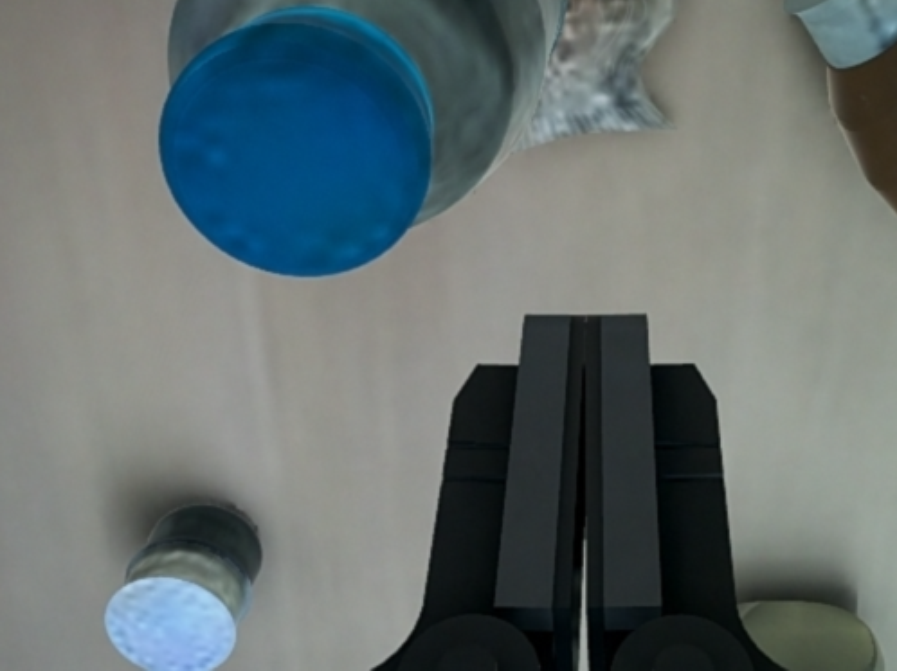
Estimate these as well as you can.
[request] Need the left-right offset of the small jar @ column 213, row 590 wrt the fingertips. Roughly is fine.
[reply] Just about 11 centimetres to the left.
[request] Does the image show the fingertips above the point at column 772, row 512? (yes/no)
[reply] Yes.
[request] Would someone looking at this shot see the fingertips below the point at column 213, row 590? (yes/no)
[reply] No.
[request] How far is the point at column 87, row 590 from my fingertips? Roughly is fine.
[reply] Close to 32 centimetres.
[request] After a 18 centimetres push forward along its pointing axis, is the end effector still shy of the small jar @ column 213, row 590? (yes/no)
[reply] no
